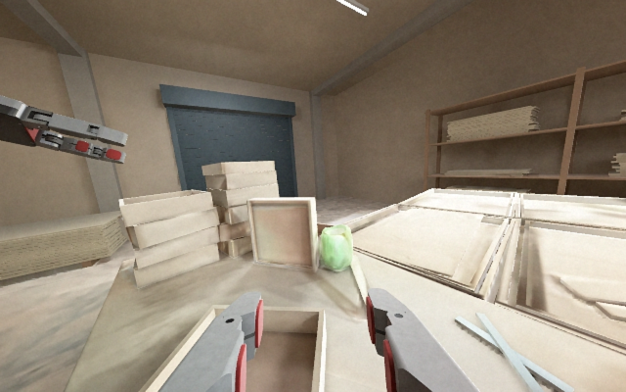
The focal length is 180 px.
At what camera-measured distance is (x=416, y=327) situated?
0.379ft

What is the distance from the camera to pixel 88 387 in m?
0.260

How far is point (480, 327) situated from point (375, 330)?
31.0cm

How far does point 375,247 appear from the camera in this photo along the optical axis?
26.72 inches

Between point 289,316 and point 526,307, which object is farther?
point 526,307

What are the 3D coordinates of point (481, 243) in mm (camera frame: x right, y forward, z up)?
(618, 666, -174)

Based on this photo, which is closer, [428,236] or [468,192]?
[428,236]

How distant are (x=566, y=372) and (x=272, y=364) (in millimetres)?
394

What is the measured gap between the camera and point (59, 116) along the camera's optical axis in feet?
1.405

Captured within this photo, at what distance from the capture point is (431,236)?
712 millimetres

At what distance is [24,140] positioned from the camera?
448mm

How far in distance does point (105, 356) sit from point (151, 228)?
25.7cm

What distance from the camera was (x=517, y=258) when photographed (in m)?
0.559

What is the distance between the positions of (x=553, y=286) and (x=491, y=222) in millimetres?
500

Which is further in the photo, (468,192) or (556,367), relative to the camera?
(468,192)

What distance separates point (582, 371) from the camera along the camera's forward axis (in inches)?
9.44

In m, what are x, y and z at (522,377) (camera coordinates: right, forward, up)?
(0.264, 0.229, -0.228)
